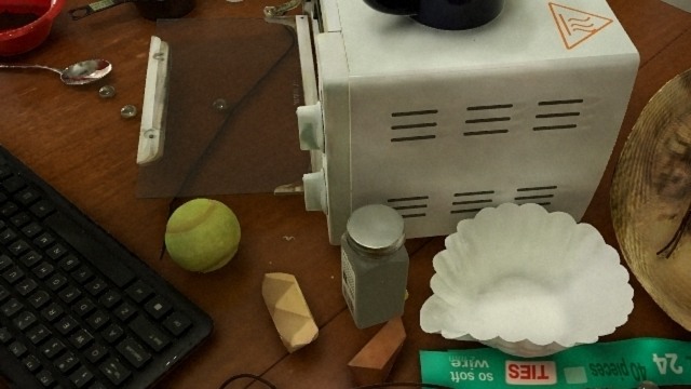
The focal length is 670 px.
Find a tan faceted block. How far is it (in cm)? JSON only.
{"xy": [278, 295], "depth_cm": 54.7}
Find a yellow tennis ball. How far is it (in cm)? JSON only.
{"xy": [213, 233], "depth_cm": 55.3}
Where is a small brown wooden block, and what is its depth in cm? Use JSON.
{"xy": [381, 353], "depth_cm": 51.7}
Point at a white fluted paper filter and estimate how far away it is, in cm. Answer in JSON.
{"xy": [501, 289], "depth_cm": 57.7}
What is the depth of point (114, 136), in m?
0.710
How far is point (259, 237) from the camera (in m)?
0.620
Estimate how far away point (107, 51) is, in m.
0.807
